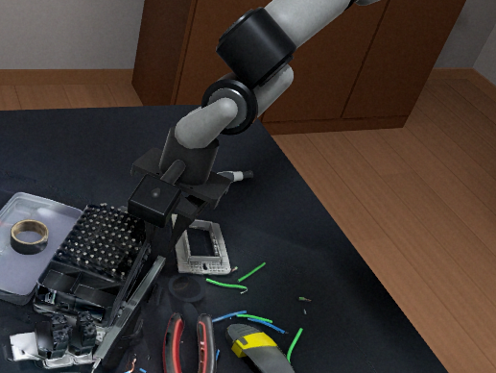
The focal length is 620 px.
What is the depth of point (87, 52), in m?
2.513
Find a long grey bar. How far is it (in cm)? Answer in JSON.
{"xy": [127, 310], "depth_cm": 69.7}
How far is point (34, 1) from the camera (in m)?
2.293
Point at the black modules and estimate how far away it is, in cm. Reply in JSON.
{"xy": [67, 345], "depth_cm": 63.3}
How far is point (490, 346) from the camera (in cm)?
191.3
